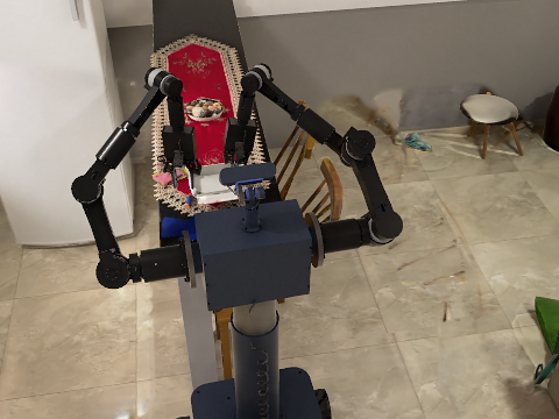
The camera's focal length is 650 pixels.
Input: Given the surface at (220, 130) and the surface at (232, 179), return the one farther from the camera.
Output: The surface at (220, 130).
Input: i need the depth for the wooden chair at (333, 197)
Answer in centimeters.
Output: Depth: 244 centimetres.
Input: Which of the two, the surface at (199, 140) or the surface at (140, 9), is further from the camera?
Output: The surface at (140, 9) is farther.
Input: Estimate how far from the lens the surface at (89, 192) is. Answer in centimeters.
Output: That's 183 centimetres.
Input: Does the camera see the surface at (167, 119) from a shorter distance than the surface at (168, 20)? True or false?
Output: True
